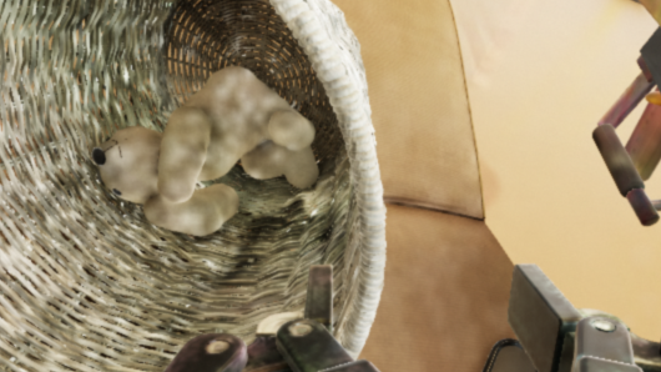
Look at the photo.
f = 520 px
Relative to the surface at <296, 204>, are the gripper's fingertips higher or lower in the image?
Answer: lower
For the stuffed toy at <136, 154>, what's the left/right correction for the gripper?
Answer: left 163 millimetres
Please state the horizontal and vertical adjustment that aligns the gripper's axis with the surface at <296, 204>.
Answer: left 60 millimetres; down 52 millimetres
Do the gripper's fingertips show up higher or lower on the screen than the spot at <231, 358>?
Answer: higher
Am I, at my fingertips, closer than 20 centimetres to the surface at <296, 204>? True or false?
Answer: false
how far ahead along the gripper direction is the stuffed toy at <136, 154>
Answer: 206 millimetres
